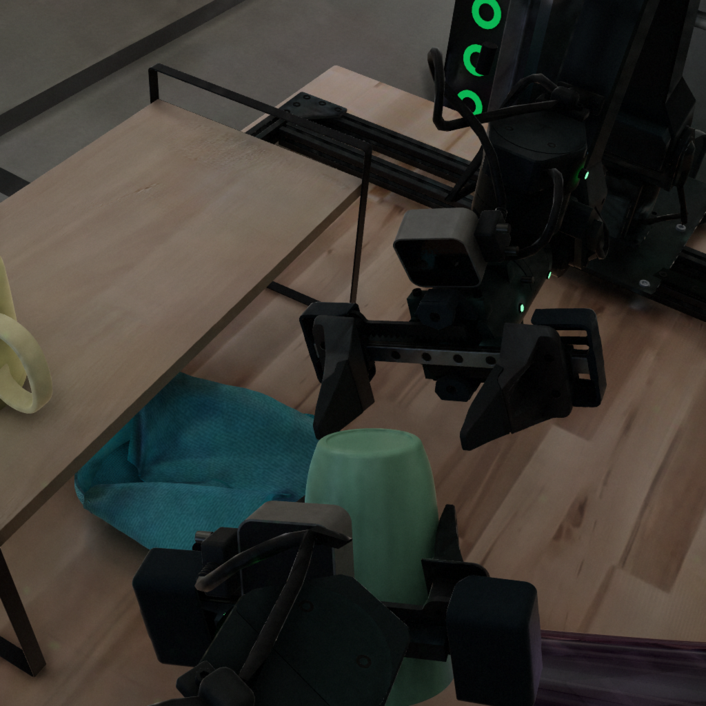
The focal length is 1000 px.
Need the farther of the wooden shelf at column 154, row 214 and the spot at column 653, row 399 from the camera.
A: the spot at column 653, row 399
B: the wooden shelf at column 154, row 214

A: the spot at column 653, row 399

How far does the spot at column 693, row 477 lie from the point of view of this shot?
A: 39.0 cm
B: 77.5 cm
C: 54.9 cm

B: 77.5 cm

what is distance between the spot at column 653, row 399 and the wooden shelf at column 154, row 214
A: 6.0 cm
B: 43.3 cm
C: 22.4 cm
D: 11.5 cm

B: 43.3 cm

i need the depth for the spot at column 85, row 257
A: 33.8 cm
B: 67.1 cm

B: 67.1 cm

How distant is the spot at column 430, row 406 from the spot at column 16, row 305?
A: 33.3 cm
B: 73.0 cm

A: 33.3 cm

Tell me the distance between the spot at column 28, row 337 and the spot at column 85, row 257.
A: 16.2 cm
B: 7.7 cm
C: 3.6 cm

A: 16.2 cm

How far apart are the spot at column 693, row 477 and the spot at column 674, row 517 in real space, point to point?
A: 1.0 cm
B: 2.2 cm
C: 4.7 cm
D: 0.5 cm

C: 4.7 cm

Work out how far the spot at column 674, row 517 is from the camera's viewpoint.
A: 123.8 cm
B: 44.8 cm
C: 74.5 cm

C: 74.5 cm

